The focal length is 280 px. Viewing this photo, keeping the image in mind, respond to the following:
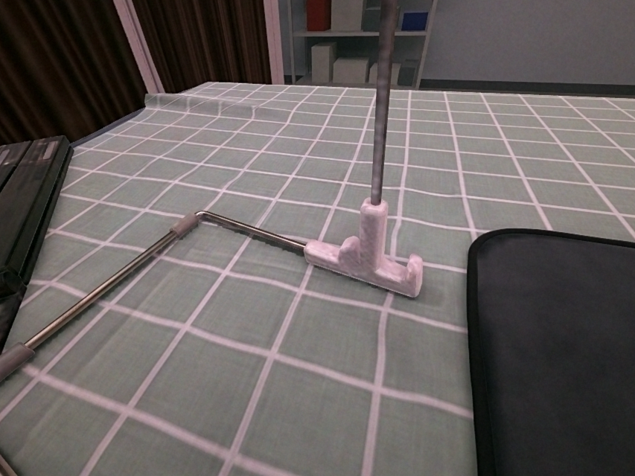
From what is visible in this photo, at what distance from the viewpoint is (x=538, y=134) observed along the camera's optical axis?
306mm

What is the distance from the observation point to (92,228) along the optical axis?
0.644 ft

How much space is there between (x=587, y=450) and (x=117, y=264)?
234mm

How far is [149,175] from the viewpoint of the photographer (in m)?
0.25

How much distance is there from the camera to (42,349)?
127 millimetres

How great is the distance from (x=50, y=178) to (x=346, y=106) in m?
0.34

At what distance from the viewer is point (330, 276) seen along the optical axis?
0.535 feet

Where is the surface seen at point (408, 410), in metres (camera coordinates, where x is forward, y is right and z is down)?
(0.112, 0.035, 0.067)

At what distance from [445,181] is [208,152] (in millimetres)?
230

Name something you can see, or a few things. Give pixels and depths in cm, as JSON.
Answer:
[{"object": "wire rack stand", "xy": [346, 259], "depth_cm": 15.3}]

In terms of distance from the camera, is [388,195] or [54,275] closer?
[54,275]

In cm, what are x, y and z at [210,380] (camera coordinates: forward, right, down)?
(11.9, -4.7, 6.2)

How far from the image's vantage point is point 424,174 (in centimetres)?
24.6

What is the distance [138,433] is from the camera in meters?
0.10

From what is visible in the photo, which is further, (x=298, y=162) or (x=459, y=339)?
(x=298, y=162)

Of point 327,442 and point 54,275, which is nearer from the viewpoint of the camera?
point 327,442

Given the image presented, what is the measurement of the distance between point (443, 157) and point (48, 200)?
0.34 meters

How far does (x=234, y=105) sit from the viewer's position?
1.230 ft
